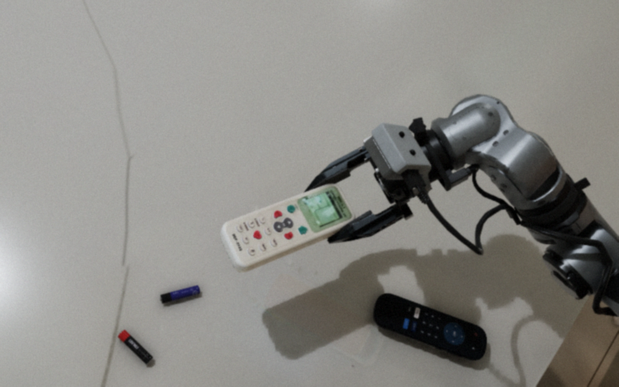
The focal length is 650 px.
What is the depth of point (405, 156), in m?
0.564
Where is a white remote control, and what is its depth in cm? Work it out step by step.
Pixel: (240, 238)
Endpoints: (226, 251), (348, 201)
Size in the image = √((348 − 226)² + (251 − 201)²) = 132 px
Real size ≈ 13.3 cm
Distance = focal length × real size / size in the image = 650 × 13.3 / 132 = 65.5 cm
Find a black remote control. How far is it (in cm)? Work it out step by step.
Pixel: (393, 317)
Endpoints: (374, 306), (485, 347)
Size in the image = √((485 − 374)² + (347 − 306)²) = 118 px
Real size ≈ 14.1 cm
Distance = focal length × real size / size in the image = 650 × 14.1 / 118 = 77.7 cm
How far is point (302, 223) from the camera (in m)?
0.626
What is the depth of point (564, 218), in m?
0.629
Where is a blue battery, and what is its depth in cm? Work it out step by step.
Pixel: (172, 297)
Endpoints: (160, 299), (199, 289)
Size in the image = √((199 − 160)² + (299 − 289)²) = 40 px
Real size ≈ 4.4 cm
Distance = focal length × real size / size in the image = 650 × 4.4 / 40 = 71.5 cm
